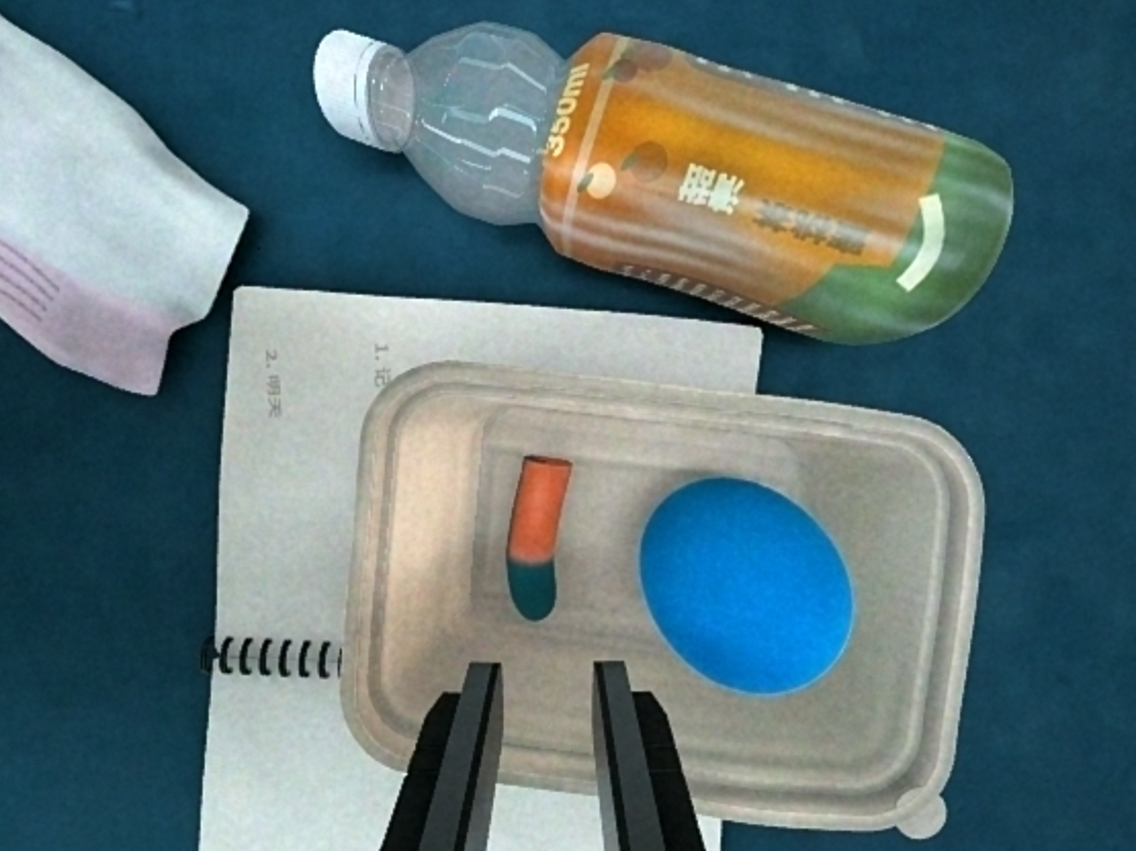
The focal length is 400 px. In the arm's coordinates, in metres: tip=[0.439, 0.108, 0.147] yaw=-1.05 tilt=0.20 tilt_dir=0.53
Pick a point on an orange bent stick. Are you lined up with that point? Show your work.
Orange bent stick: pixel (537, 534)
Going straight down, the gripper lands at: (551, 575)
Error right in the image ≈ -0.005 m
Error up in the image ≈ 0.017 m
Image right, in the arm's axes = (cos(yaw), sin(yaw)) = (cos(-1.05), sin(-1.05)) = (0.498, -0.867)
Image up, in the arm's axes = (-sin(yaw), cos(yaw)) = (0.867, 0.498)
Move = error right * image right + error up * image up = -0.005 * (0.498, -0.867) + 0.017 * (0.867, 0.498) = (0.012, 0.013) m
Target = tip + move = (0.439, 0.108) + (0.012, 0.013) = (0.451, 0.121) m
Distance to move = sqrt(0.012^2 + 0.013^2) = 0.018 m
Lined up (within 0.02 m)? 0.018 < 0.02, so yes
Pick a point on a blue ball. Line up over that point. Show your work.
Blue ball: pixel (789, 590)
Going straight down, the gripper lands at: (551, 575)
Error right in the image ≈ 0.062 m
Error up in the image ≈ 0.018 m (measured parallel to the ground, though from here the point appears below the landing spot)
Image right, in the arm's axes = (cos(yaw), sin(yaw)) = (cos(-1.05), sin(-1.05)) = (0.498, -0.867)
Image up, in the arm's axes = (-sin(yaw), cos(yaw)) = (0.867, 0.498)
Move = error right * image right + error up * image up = 0.062 * (0.498, -0.867) + 0.018 * (0.867, 0.498) = (0.046, -0.045) m
Target = tip + move = (0.439, 0.108) + (0.046, -0.045) = (0.485, 0.063) m
Distance to move = sqrt(0.046^2 + (-0.045)^2) = 0.064 m
Lined up before the move (within 0.02 m)? 0.064 >= 0.02, so no
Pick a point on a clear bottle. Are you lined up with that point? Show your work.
Clear bottle: pixel (705, 183)
Going straight down, the gripper lands at: (551, 575)
Error right in the image ≈ 0.042 m
Error up in the image ≈ 0.126 m
Image right, in the arm's axes = (cos(yaw), sin(yaw)) = (cos(-1.05), sin(-1.05)) = (0.498, -0.867)
Image up, in the arm's axes = (-sin(yaw), cos(yaw)) = (0.867, 0.498)
Move = error right * image right + error up * image up = 0.042 * (0.498, -0.867) + 0.126 * (0.867, 0.498) = (0.130, 0.026) m
Target = tip + move = (0.439, 0.108) + (0.130, 0.026) = (0.569, 0.134) m
Distance to move = sqrt(0.130^2 + 0.026^2) = 0.133 m
Lined up (within 0.02 m)? 0.133 >= 0.02, so no
